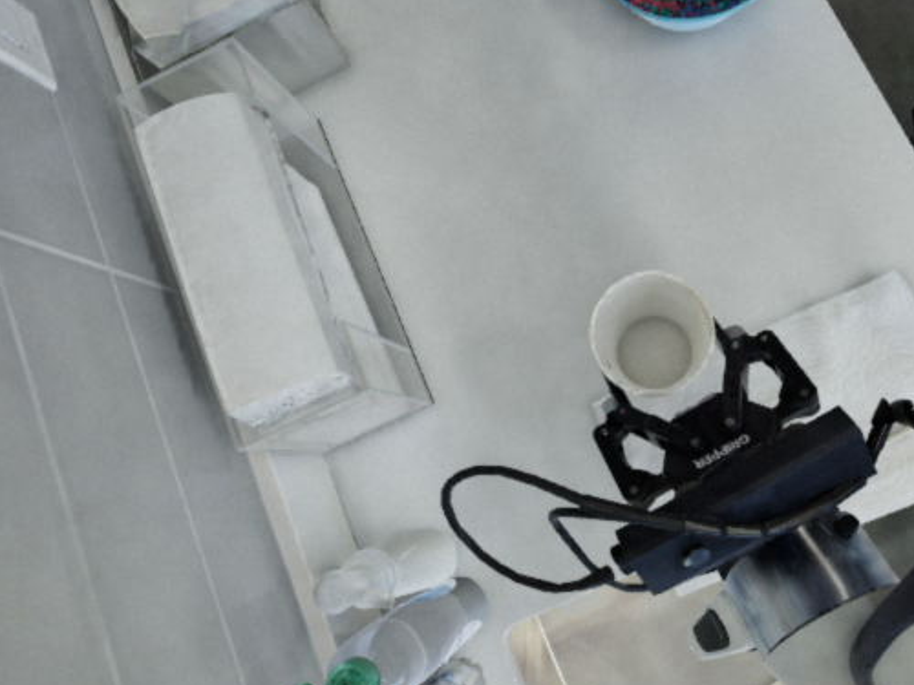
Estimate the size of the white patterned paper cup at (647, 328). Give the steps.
Physical size ≈ 8.5 cm
Endpoints: (607, 288), (696, 378)
Apparent size = √((696 - 607)² + (378 - 288)²) = 127 px
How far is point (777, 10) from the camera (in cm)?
71.8
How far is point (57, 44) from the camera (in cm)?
61.8
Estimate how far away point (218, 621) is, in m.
0.490
